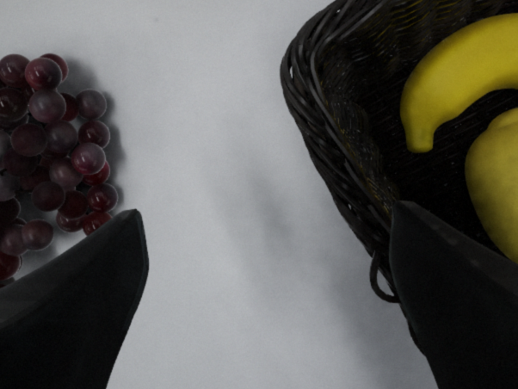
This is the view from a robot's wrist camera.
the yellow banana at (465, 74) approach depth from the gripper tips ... 8.7 centimeters
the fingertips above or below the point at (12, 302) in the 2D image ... Above
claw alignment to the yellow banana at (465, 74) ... Right 9.1 centimeters and up 2.7 centimeters
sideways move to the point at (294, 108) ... Right 1.1 centimeters
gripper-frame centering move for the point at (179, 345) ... Left 5.2 centimeters and down 15.2 centimeters
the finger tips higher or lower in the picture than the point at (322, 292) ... Higher
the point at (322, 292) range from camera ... 25.5 centimeters
